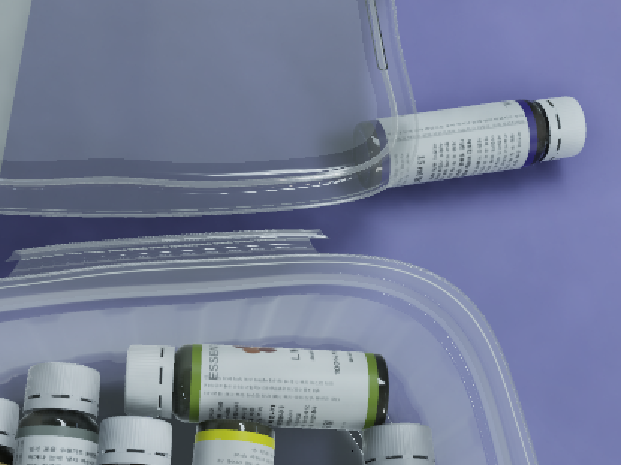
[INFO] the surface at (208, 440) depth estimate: 26 centimeters
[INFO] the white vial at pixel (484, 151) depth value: 32 centimeters
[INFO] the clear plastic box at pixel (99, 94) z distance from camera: 29 centimeters
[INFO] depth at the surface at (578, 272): 33 centimeters
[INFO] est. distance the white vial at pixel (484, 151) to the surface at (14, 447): 18 centimeters
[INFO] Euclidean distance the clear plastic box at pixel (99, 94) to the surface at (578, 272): 17 centimeters
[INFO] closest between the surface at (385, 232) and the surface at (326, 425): the surface at (326, 425)
